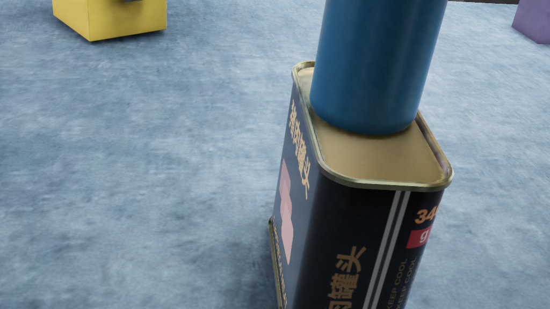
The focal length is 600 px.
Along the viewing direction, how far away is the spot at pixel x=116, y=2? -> 469 mm
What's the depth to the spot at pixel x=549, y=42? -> 597 mm
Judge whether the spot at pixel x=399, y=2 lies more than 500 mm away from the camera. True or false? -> false
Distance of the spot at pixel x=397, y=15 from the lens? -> 189 mm
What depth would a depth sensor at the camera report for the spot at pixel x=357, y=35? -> 196 mm
